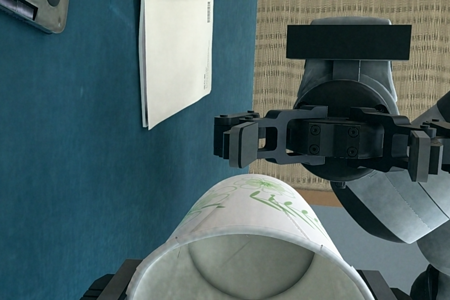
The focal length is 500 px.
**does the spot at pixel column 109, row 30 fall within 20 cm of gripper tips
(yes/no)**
no

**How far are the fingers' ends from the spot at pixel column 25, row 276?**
approx. 24.9 cm

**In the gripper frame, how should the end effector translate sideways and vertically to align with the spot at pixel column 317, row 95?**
right 4.5 cm, up 5.0 cm

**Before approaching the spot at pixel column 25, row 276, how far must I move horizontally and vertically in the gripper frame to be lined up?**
left 15.7 cm, down 7.3 cm

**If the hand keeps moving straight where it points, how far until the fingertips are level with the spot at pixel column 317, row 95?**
approx. 22.0 cm

